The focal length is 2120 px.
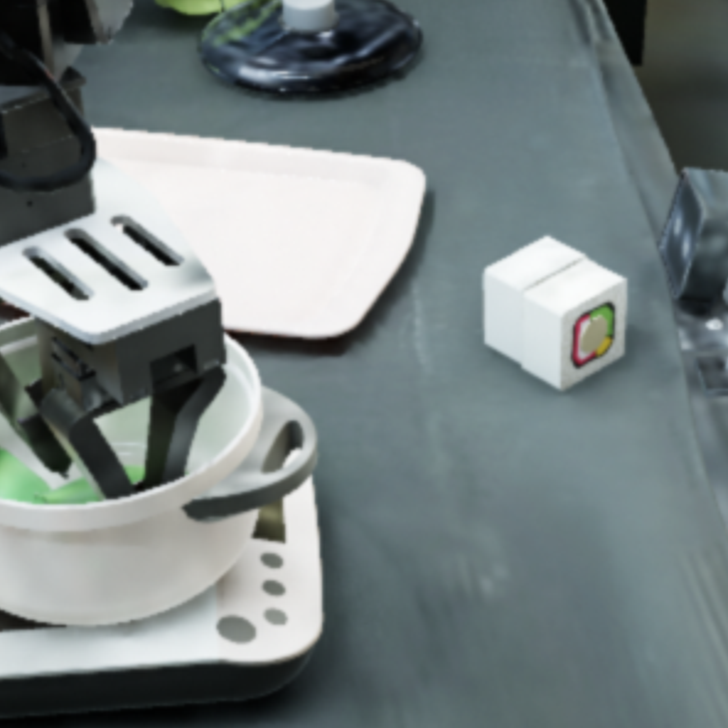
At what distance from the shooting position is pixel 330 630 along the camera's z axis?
723mm

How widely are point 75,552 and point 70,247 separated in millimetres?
97

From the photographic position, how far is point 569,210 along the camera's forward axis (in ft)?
3.126

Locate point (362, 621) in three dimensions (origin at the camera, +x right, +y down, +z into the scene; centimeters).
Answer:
(0.0, 8.9, 72.7)

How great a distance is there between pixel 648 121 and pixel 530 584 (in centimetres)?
35.0

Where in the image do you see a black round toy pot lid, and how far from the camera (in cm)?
(276,35), 107.8 cm

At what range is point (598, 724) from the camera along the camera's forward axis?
68.1cm

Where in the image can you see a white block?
[566,335]

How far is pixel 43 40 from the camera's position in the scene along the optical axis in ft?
1.954

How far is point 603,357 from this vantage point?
0.846 m

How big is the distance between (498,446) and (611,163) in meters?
0.227

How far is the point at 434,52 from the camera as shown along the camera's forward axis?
1.089m

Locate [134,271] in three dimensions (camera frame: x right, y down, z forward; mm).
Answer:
(-66, -26, 606)

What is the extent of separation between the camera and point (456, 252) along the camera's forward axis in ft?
3.039

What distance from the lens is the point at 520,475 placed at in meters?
0.792
